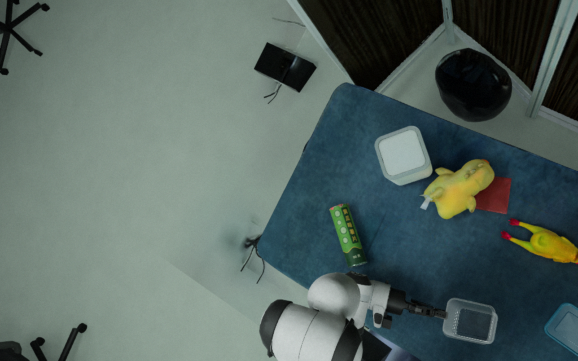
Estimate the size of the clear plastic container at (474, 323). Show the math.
Actual size ≈ 11.5 cm
Edges: (466, 341), (474, 302)
Apparent size = √((474 − 466)² + (341 − 302)²) = 40 px
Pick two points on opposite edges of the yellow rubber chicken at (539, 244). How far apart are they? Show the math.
Actual size ≈ 7.9 cm
Edges: (536, 254), (546, 229)
Apparent size = √((546 − 536)² + (254 − 229)²) = 27 px
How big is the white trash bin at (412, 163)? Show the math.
Actual size ≈ 14.1 cm
Edges: (379, 164), (426, 148)
Apparent size = √((426 − 379)² + (164 − 148)²) = 50 px
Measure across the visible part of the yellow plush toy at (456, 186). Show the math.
Actual size ≈ 19.6 cm
Edges: (439, 215), (473, 159)
Apparent size = √((473 − 439)² + (215 − 159)²) = 66 px
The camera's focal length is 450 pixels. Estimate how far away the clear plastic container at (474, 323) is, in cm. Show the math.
Distance = focal length × actual size / apparent size = 450 × 11.5 / 40 = 129.4 cm
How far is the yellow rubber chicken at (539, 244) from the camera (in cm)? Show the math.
Distance = focal length × actual size / apparent size = 450 × 7.9 / 27 = 131.7 cm
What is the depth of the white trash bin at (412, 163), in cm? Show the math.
Distance = focal length × actual size / apparent size = 450 × 14.1 / 50 = 126.9 cm
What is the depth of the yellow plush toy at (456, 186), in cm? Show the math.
Distance = focal length × actual size / apparent size = 450 × 19.6 / 66 = 133.6 cm
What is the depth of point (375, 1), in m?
1.555
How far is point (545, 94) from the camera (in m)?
1.762
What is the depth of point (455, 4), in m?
1.845
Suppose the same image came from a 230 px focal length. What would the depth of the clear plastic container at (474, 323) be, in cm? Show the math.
Distance = focal length × actual size / apparent size = 230 × 11.5 / 40 = 66.1 cm
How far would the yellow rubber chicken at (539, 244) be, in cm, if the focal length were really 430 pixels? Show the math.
Distance = focal length × actual size / apparent size = 430 × 7.9 / 27 = 125.8 cm
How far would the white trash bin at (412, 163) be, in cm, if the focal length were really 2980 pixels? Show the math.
Distance = focal length × actual size / apparent size = 2980 × 14.1 / 50 = 840.4 cm
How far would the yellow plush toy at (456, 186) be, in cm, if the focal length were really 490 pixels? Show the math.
Distance = focal length × actual size / apparent size = 490 × 19.6 / 66 = 145.5 cm
